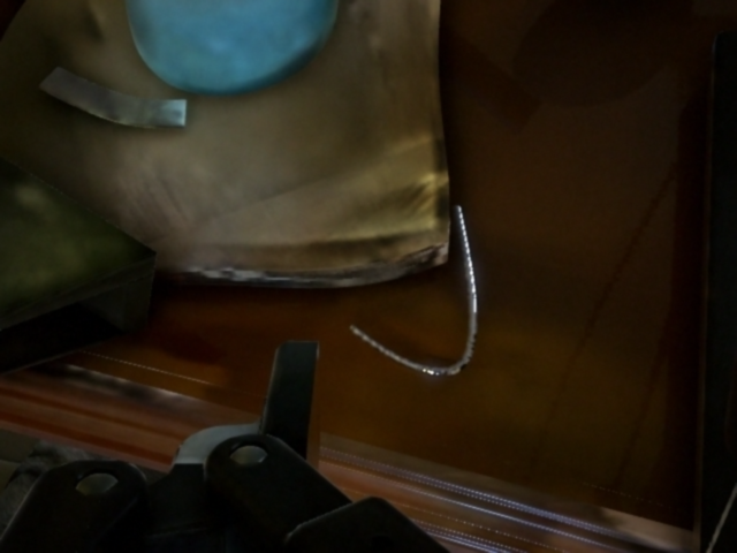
For this image, determine the depth of pixel (708,130). [mm] Say it as you would aloud.
two hundred fifty millimetres
Give an estimate of the distance between pixel (708,130) and pixel (259,414). [mm] Say it as you would aloud.
one hundred forty-eight millimetres
Compute the depth of pixel (259,414) in camera coordinates. [mm] Say it as you would aloud.
two hundred forty millimetres
How far into the scene is pixel (285,217), counting from the camera? [mm] Say it as you would aloud.
two hundred forty-five millimetres
